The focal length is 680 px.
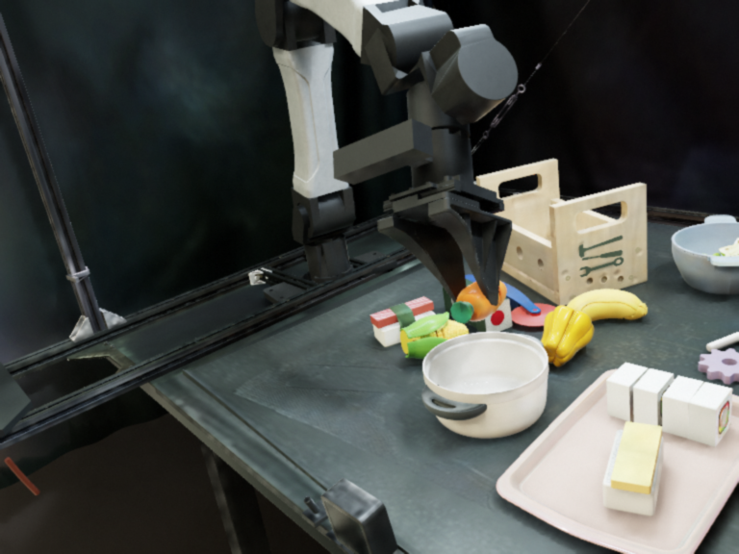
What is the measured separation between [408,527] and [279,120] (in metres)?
0.778

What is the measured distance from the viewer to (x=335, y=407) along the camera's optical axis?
0.703 meters

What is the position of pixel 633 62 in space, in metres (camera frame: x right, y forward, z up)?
(0.395, 1.016, 0.321)

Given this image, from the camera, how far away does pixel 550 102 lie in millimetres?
1150

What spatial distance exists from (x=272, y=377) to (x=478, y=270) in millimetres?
297

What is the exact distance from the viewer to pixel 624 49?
102.2 cm

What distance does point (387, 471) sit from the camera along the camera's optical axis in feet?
1.944

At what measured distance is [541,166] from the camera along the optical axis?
98.8 cm

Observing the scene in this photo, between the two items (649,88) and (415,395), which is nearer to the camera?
(415,395)

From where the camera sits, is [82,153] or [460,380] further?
[82,153]

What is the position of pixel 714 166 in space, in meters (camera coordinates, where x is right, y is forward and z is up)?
(0.494, 0.974, 0.158)

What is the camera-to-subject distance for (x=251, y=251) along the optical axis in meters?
1.154

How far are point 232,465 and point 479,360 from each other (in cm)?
27.0

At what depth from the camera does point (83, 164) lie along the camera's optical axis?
0.903m

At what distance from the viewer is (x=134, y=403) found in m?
1.033

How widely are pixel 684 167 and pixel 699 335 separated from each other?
1.251 feet

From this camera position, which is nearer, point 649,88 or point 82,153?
point 82,153
